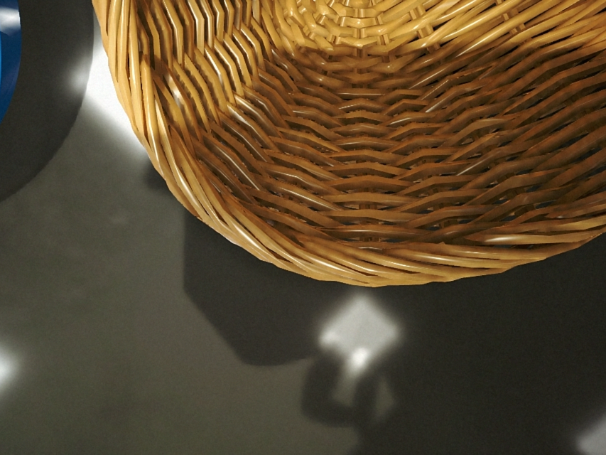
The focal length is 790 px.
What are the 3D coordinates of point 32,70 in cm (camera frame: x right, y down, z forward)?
(-7.5, -4.4, 22.2)

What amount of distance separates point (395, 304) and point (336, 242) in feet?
0.233

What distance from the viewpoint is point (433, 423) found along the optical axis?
0.828 feet

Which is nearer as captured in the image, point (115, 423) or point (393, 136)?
point (393, 136)

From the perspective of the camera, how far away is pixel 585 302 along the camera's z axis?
23.9cm

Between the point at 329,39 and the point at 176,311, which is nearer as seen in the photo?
the point at 329,39

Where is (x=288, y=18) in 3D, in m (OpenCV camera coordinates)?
(-0.004, -0.055, 0.211)

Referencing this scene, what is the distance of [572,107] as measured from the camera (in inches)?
7.26

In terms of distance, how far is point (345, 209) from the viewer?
186 millimetres

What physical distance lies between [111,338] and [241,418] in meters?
0.048

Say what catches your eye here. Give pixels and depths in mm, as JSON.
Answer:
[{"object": "wicker basket", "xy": [206, 72], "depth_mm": 188}]

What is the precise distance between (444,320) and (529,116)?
0.076 m

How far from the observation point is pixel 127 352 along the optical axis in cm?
24.7

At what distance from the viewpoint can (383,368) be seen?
0.810ft

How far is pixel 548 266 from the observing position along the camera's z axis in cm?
23.6

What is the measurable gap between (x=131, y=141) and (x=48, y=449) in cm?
10.7

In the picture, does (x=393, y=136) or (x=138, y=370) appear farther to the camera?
(x=138, y=370)

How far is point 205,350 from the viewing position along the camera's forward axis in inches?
9.71
